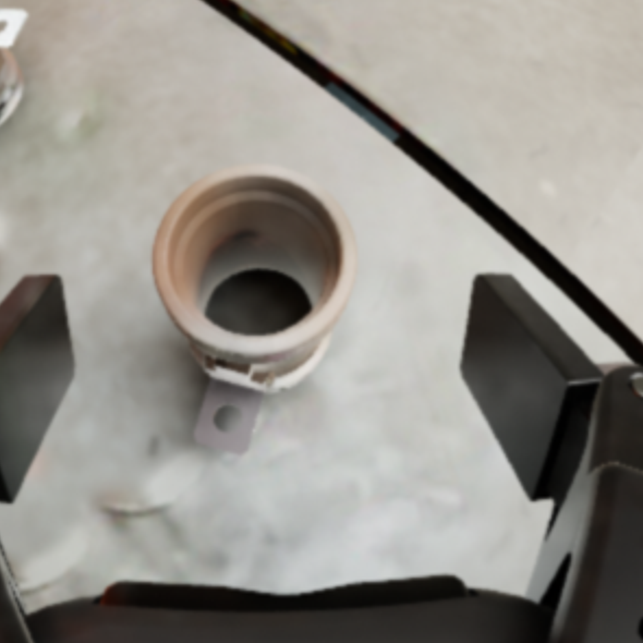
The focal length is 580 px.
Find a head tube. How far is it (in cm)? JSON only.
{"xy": [232, 208], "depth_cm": 17.7}
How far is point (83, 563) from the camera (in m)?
0.20
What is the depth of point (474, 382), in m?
0.10
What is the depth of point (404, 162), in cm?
25.9
